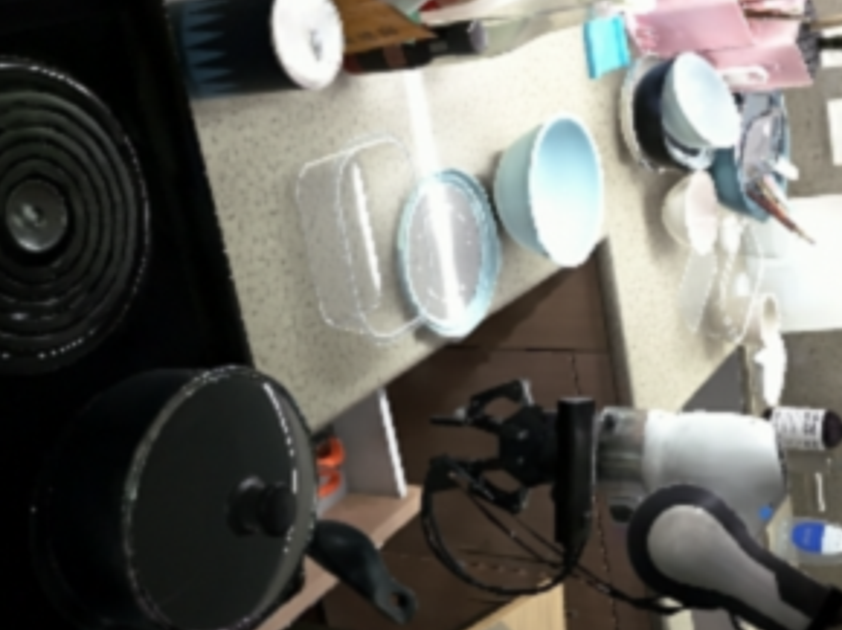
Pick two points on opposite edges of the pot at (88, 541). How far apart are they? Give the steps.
True size ≈ 16.5 cm
Opposite edges: (95, 612), (136, 374)
Size in pixels = √((136 − 95)² + (612 − 374)²) = 242 px
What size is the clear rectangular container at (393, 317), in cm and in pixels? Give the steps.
True size ≈ 20.1 cm
Opposite edges: (347, 142), (388, 345)
Size in pixels = √((388 − 347)² + (345 − 142)²) = 207 px
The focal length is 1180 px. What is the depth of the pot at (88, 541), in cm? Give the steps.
Depth = focal length × true size / size in pixels = 1180 × 16.5 / 242 = 80.5 cm
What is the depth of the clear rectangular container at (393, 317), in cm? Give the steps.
Depth = focal length × true size / size in pixels = 1180 × 20.1 / 207 = 114.6 cm
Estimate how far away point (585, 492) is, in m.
1.096
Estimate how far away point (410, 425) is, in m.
2.037
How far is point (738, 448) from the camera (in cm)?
109.4
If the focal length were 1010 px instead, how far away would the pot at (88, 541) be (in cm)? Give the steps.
Depth = focal length × true size / size in pixels = 1010 × 16.5 / 242 = 68.9 cm
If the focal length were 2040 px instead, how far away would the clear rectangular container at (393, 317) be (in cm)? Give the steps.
Depth = focal length × true size / size in pixels = 2040 × 20.1 / 207 = 198.1 cm
